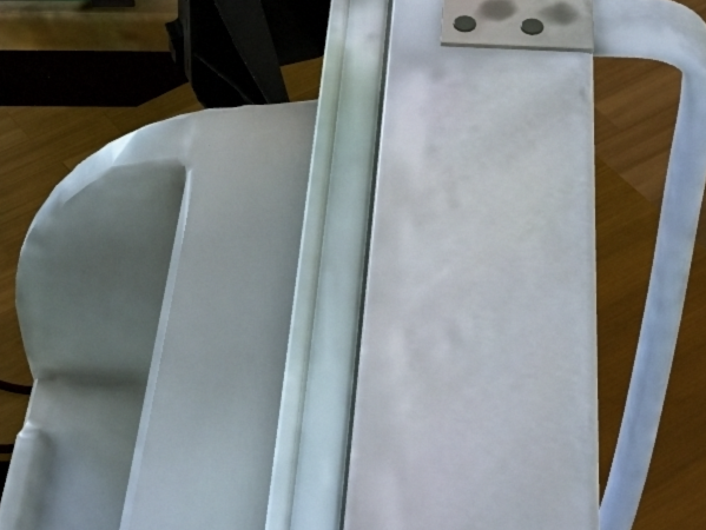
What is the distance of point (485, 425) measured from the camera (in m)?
0.573

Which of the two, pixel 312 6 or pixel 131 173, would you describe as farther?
pixel 312 6

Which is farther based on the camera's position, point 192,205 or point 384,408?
point 192,205

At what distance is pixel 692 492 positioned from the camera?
203.4 cm

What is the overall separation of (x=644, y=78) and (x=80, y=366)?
1779 millimetres

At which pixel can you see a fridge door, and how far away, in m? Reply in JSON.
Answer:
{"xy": [296, 351], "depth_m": 0.598}

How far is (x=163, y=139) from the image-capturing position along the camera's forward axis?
27.83 inches

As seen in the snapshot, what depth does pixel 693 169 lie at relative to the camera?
0.728 m

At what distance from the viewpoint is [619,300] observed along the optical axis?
2.217m

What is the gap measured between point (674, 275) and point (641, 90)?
1725mm

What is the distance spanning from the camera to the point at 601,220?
7.557 feet

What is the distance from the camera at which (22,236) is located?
89.09 inches

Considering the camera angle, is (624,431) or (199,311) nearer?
(199,311)

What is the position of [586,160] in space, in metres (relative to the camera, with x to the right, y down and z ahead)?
(0.075, -0.033, 0.648)

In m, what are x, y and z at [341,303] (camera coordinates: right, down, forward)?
(-0.004, 0.012, 0.611)

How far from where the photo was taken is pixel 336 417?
58.0 centimetres

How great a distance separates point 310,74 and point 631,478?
165.0 centimetres

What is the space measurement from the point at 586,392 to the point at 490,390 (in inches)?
1.08
